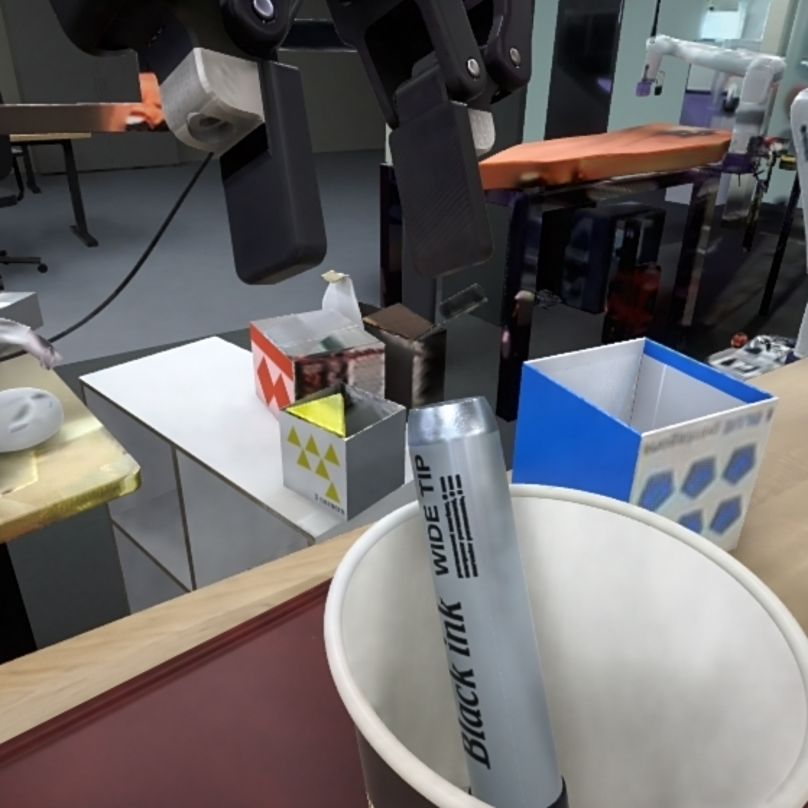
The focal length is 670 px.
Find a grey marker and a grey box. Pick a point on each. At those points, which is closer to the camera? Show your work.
Grey marker: at (467, 578), depth ~ 14.2 cm
Grey box: at (325, 437), depth ~ 79.8 cm
Comparison: 14.2 < 79.8
Closer: grey marker
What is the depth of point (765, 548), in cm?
37.0
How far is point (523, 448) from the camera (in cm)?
38.4
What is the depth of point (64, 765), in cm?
21.3
